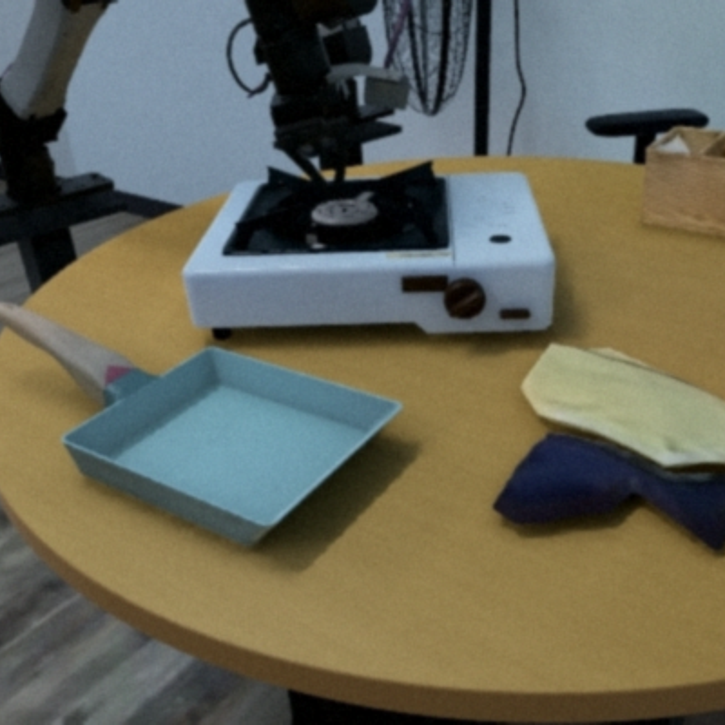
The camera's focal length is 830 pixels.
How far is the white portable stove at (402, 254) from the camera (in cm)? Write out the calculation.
Actual size ~ 33.6 cm
Endpoints: (188, 261), (552, 250)
Size in pixels = sqrt((552 - 188)**2 + (261 - 250)**2) = 364 px
Depth = focal length * actual size / size in pixels = 830 * 33.6 / 364 = 76.6 cm
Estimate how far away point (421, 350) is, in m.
0.773
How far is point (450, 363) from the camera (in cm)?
75.1
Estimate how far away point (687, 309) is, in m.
0.831
